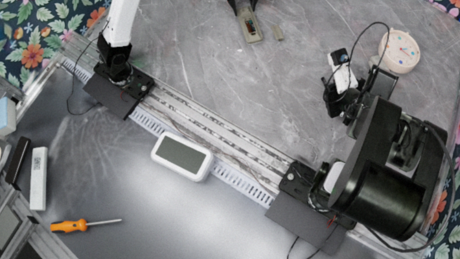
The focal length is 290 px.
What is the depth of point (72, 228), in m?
0.65
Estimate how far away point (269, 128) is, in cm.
69.2
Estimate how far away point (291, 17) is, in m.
0.81
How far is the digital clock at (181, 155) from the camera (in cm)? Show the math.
Actual size ≈ 14.0 cm
Edge pixels: (156, 143), (210, 170)
Apparent size = √((210 - 156)² + (170 - 143)²) = 60 px
Depth = focal length × actual size / apparent size = 290 × 14.0 / 60 = 67.7 cm
